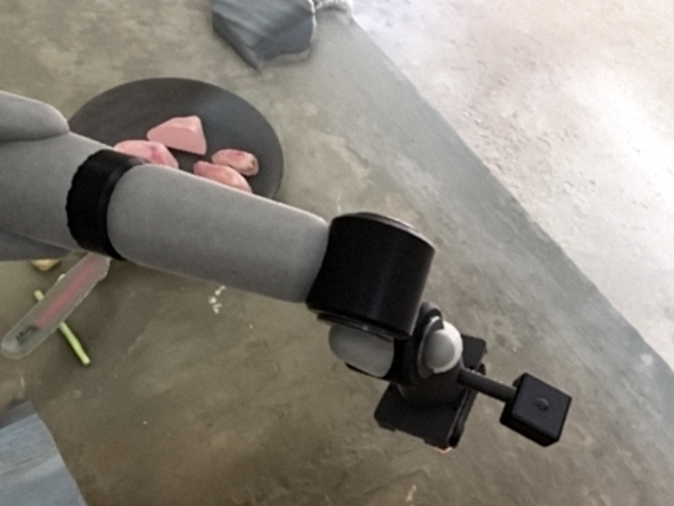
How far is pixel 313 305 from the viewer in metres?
0.274

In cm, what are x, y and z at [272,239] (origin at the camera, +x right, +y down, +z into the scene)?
(-3.3, -0.3, 27.9)

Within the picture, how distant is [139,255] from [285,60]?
644 millimetres

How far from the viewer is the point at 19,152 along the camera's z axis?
307 millimetres

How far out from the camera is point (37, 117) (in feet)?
1.019

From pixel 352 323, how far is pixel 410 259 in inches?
1.80

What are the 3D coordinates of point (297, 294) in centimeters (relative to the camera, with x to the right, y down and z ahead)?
(-2.0, 2.8, 28.5)

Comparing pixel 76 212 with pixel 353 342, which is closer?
pixel 353 342

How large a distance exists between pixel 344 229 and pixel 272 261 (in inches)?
1.69

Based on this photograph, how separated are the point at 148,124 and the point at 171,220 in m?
0.507

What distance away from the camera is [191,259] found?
0.952ft

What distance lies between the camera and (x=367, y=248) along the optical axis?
26.6 cm

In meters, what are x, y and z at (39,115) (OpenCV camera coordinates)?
(-0.165, -0.072, 0.312)

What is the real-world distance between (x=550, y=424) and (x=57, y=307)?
47.5 cm

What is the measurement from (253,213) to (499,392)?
0.225 metres

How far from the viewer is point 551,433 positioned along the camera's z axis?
34.2cm

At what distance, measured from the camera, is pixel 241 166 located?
0.710 m

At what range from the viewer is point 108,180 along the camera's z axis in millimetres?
297

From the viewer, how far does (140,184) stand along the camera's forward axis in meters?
0.296
